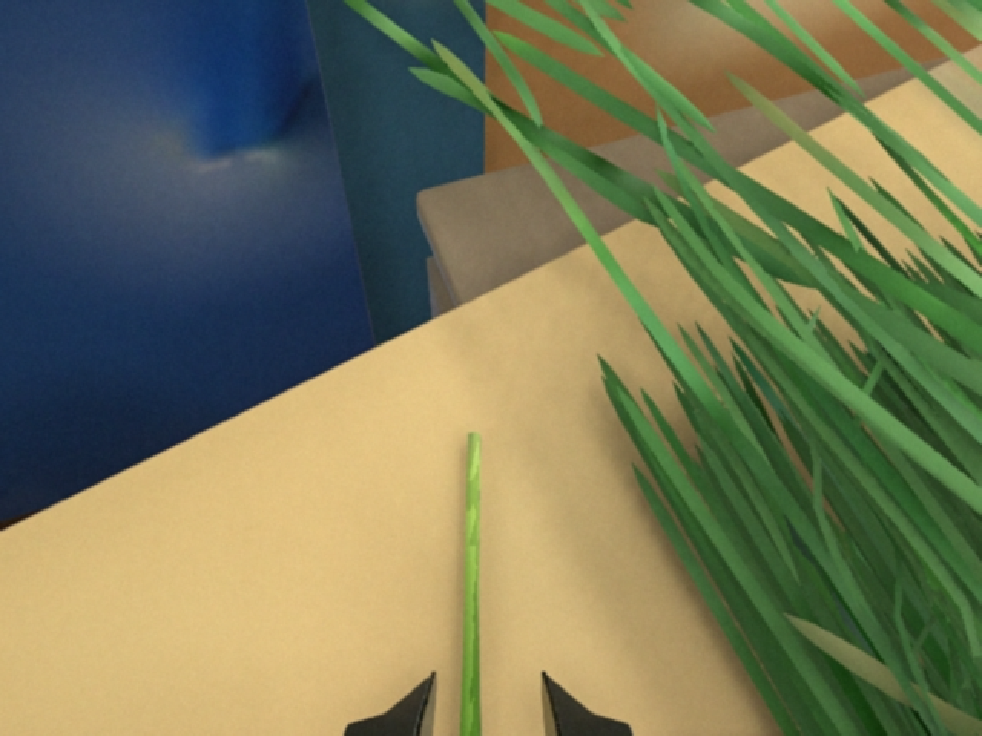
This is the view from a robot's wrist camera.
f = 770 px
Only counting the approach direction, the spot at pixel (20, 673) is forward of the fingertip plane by 2 cm.
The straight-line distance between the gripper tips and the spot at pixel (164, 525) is 9 cm.
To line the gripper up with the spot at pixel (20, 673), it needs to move 11 cm left.
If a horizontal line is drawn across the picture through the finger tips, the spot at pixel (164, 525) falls above it.
